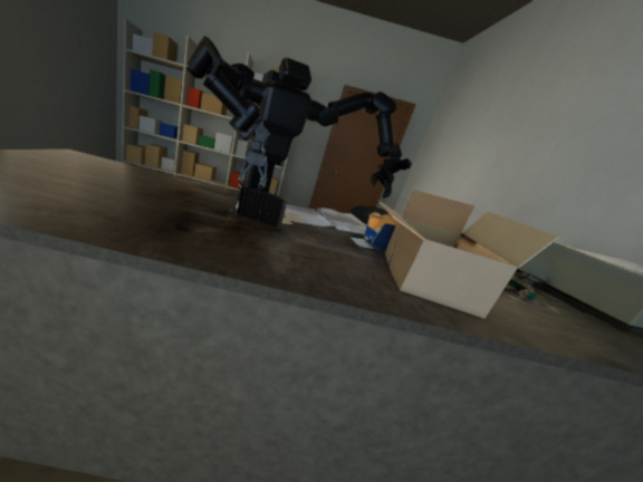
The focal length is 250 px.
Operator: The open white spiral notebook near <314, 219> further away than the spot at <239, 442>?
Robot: yes
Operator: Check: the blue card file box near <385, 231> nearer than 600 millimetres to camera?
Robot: no
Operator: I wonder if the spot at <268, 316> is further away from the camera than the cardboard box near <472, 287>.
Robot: no
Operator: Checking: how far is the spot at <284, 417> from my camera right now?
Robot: 730 millimetres
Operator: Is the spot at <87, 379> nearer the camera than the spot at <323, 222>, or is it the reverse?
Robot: the spot at <87, 379>
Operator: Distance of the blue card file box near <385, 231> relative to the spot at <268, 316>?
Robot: 583 millimetres
